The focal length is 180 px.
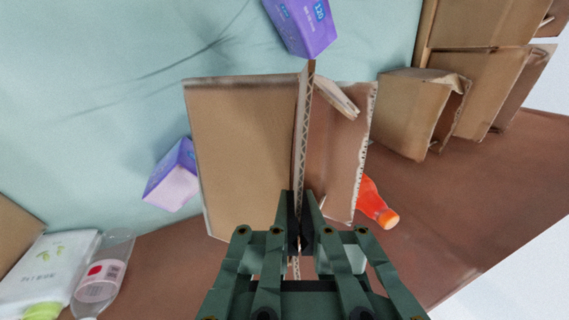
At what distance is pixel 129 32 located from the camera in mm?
312

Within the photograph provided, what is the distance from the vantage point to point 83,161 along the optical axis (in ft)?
1.25

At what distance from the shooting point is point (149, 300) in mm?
379

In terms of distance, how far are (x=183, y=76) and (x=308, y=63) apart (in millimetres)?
376

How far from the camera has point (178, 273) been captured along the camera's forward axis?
0.42 m

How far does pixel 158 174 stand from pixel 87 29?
10.15 inches

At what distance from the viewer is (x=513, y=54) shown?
0.40 m

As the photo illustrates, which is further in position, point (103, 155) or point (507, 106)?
point (507, 106)

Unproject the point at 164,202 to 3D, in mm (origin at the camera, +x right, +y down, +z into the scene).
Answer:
(-234, 83, 354)

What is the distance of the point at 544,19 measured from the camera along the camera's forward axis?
1.277ft

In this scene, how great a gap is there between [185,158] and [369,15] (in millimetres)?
542

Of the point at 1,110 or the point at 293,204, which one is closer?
the point at 293,204

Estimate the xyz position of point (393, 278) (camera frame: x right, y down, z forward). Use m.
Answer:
(0.048, 0.052, 0.080)

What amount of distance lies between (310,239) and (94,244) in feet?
1.97

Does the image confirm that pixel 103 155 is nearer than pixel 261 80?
No

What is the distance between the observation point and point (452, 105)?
471mm

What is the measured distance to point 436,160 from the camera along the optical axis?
0.54 m
